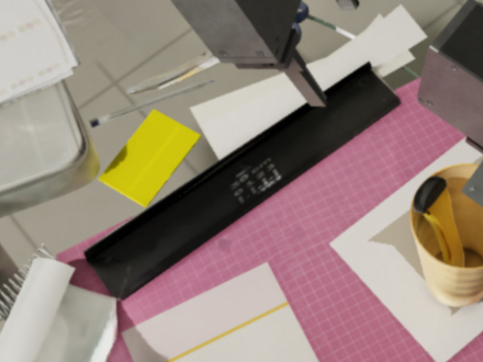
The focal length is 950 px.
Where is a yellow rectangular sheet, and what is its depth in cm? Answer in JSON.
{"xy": [148, 153], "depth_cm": 95.0}
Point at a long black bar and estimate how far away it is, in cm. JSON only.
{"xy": [259, 172], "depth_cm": 93.1}
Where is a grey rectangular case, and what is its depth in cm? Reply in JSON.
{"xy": [11, 137], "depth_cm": 92.4}
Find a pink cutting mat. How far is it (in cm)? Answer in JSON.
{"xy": [406, 138], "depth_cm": 93.9}
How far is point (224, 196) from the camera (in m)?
0.922
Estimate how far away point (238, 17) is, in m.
0.531
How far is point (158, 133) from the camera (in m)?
0.959
